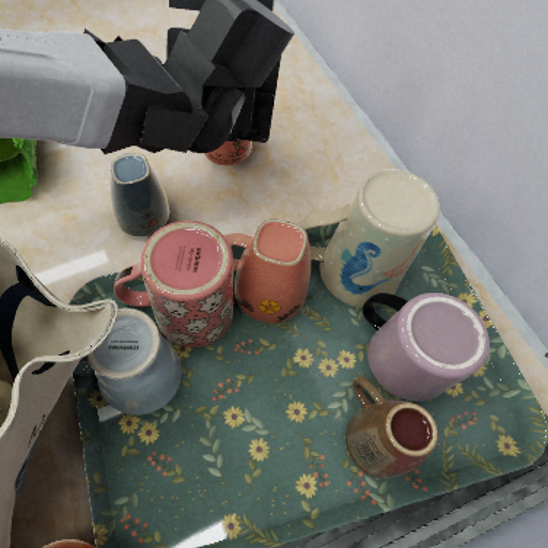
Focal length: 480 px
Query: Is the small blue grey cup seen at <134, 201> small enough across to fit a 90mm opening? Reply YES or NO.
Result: YES.
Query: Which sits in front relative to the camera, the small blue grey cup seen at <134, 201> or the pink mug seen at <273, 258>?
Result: The pink mug.
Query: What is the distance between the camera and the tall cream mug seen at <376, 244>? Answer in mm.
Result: 446mm.
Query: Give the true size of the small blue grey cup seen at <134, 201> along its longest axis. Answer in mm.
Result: 102mm.
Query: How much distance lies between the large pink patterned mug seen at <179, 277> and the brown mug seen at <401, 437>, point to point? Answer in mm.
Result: 233mm.
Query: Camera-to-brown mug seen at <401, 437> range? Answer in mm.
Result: 399mm.
